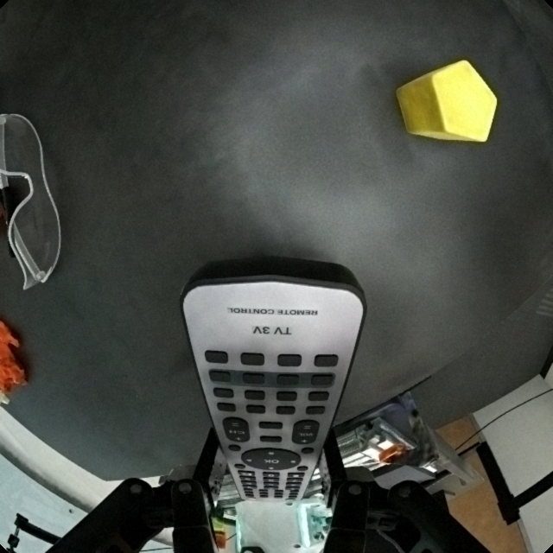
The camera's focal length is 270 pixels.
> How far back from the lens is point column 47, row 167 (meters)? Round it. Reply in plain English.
About 0.13 meters from the camera.
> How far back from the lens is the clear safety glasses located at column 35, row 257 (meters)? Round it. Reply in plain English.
About 0.13 meters from the camera.
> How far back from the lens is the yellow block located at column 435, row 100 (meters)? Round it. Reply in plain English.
About 0.08 meters from the camera.
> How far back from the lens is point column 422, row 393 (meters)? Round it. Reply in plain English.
About 1.51 meters from the camera.
